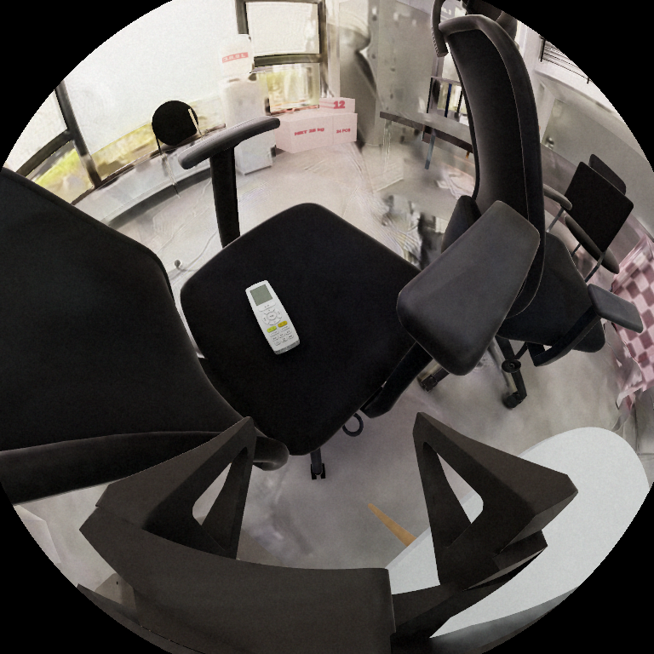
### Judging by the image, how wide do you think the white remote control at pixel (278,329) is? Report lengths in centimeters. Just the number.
5.0

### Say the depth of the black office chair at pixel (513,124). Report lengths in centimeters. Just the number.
20.1

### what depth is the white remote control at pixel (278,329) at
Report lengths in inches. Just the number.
15.9

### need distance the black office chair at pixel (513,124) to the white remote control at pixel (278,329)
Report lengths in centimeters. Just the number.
50.1

